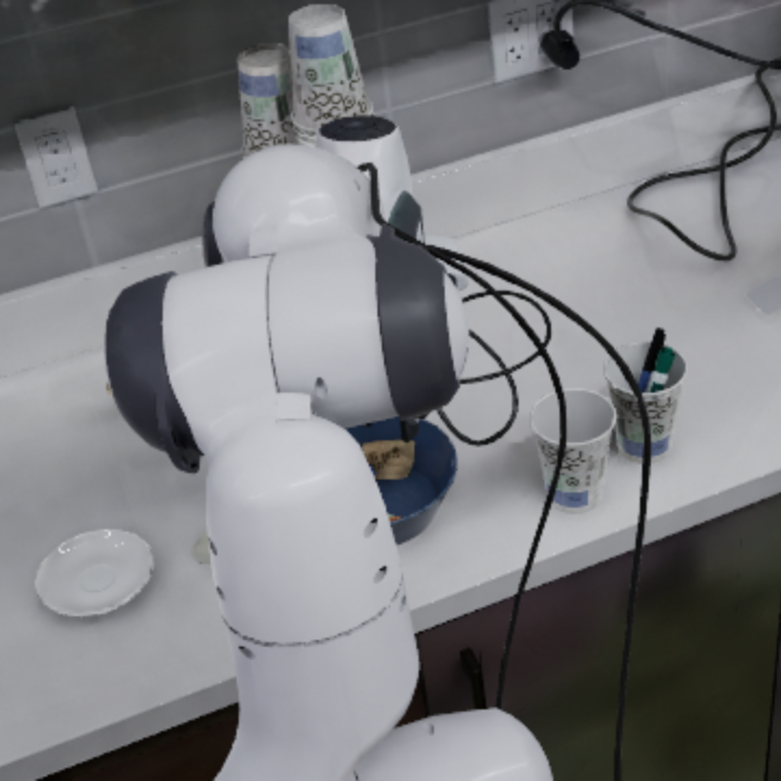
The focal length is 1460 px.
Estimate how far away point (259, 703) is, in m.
0.86
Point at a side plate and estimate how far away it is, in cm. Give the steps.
Position in the image: (74, 582)
Endpoints: (37, 572), (151, 572)
Size in the image = 151 - 37 = 114 px
Physical size ≈ 12.1 cm
Distance from the camera = focal length × physical size / size in the image = 1460 × 12.1 / 114 = 155.0 cm
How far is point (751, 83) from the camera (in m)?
2.04
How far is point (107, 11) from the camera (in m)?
1.63
